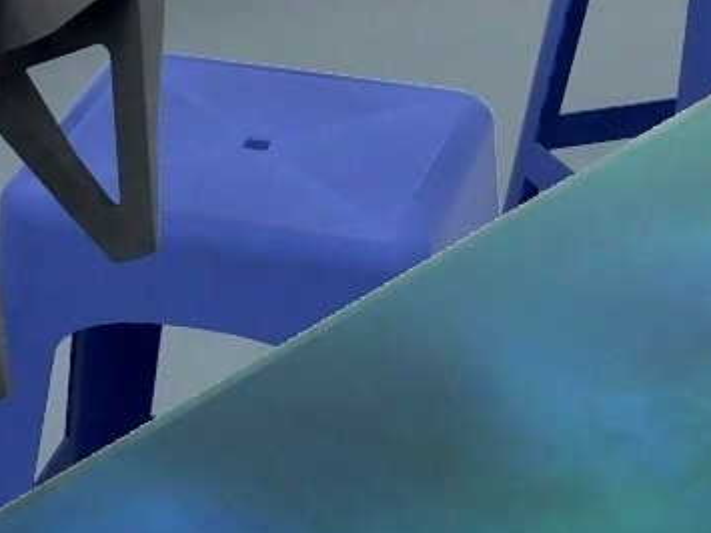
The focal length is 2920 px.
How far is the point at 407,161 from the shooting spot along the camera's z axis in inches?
71.89

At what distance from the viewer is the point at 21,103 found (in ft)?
2.628

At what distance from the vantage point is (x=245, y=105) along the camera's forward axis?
6.219ft

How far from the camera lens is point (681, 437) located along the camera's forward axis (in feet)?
3.029

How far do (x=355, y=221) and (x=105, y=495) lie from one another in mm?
876

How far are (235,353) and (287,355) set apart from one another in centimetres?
158.7

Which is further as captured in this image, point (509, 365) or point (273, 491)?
point (509, 365)

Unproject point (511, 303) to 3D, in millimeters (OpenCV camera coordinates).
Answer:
(54, 13, 1003)

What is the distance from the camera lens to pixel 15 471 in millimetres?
1806

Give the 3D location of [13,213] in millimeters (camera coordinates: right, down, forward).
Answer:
(-206, -32, 1754)

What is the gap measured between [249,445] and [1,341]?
204 mm

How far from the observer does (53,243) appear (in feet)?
5.738

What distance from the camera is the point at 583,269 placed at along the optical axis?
1.030m

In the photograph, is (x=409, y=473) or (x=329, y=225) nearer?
(x=409, y=473)

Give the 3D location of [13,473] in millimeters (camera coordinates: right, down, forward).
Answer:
(-213, 129, 1806)

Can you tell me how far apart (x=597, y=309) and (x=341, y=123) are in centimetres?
88.5

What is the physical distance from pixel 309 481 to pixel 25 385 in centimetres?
91.6

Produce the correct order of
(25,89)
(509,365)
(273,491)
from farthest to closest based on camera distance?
(509,365) → (273,491) → (25,89)

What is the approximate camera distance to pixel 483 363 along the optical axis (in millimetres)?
963

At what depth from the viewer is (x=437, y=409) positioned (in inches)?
36.73

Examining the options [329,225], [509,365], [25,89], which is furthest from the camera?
[329,225]

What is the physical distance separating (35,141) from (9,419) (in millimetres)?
1011
